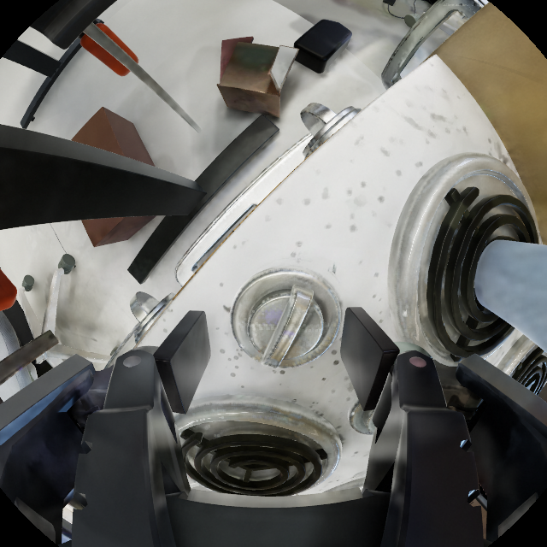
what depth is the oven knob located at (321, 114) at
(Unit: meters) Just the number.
0.120
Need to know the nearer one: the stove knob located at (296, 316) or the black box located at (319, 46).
stove knob
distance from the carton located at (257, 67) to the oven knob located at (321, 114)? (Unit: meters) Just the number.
0.507
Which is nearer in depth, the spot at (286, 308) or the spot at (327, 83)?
spot at (286, 308)
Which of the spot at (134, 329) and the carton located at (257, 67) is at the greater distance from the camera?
carton located at (257, 67)
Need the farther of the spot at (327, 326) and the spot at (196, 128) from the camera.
spot at (196, 128)
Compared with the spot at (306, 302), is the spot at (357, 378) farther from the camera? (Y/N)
N.
